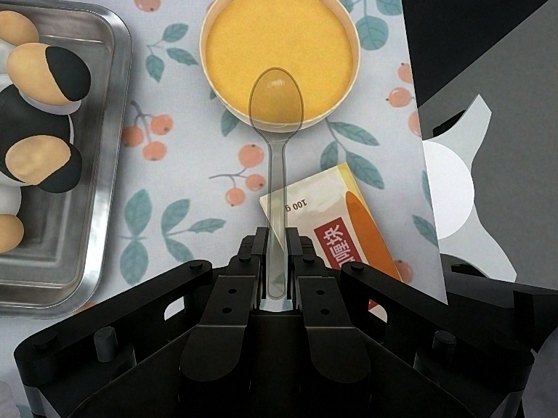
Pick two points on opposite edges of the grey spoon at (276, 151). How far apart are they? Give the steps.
Real size ≈ 13.4 cm
Edges: (276, 66), (276, 300)
Size in pixels = 300 − 66 = 234 px
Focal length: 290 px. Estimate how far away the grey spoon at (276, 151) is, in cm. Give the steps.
Depth = focal length × real size / size in pixels = 290 × 13.4 / 234 = 16.6 cm
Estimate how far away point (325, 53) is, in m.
0.22
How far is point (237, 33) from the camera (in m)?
0.21
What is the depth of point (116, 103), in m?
0.23
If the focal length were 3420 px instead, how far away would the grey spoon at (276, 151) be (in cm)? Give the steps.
Depth = focal length × real size / size in pixels = 3420 × 13.4 / 234 = 195.8 cm
